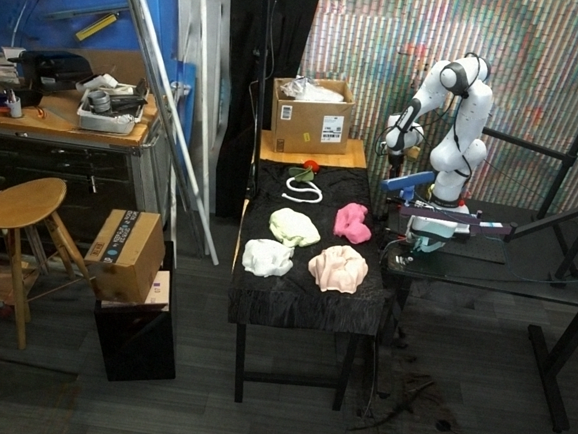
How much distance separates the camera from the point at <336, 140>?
2.68 m.
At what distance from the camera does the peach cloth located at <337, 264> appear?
1.97 m.
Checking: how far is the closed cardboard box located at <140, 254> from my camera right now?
2.16 m.
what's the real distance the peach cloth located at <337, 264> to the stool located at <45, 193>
1.45 m.
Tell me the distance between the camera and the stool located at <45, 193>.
2.44 m.
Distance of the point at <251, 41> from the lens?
2.69 m.
